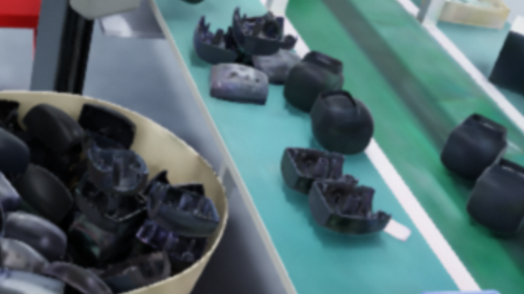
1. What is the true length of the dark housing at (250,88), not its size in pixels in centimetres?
13 cm
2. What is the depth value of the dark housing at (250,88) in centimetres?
199 cm
